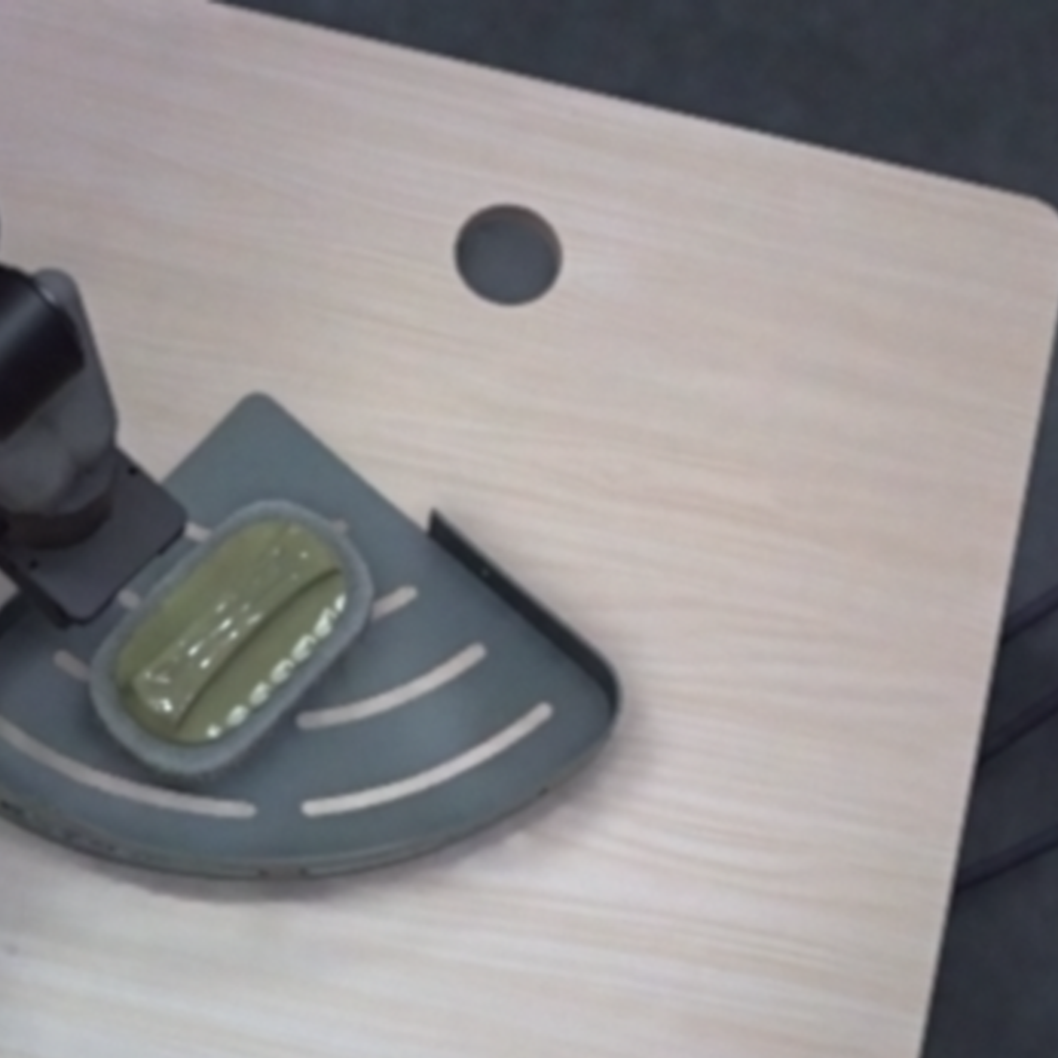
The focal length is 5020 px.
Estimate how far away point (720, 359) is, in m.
2.262
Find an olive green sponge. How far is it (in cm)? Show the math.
Pixel: (218, 704)
Opposite edges: (119, 754), (342, 532)
Size in the image = sqrt((342 - 119)^2 + (754 - 532)^2) = 315 px
True size ≈ 13.9 cm
Depth = focal length * true size / size in the image = 5020 * 13.9 / 315 = 221.5 cm
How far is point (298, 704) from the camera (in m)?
2.184
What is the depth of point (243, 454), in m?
2.214
